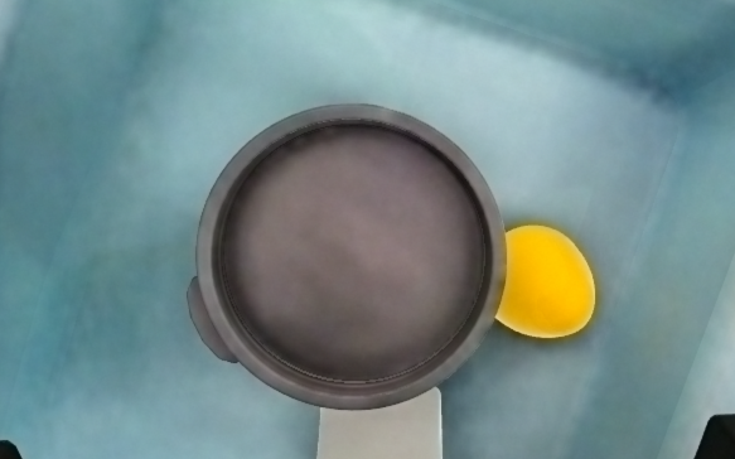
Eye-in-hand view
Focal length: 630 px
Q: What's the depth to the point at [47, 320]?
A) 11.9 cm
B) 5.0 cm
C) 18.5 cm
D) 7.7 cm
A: C
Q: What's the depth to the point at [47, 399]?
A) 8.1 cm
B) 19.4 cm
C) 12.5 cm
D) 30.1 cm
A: B
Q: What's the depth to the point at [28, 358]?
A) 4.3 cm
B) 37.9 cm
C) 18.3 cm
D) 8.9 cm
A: C
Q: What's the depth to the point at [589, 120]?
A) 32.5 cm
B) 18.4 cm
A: B
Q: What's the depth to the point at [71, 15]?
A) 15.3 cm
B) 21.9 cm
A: A
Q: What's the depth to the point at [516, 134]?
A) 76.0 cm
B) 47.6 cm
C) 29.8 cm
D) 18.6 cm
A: D
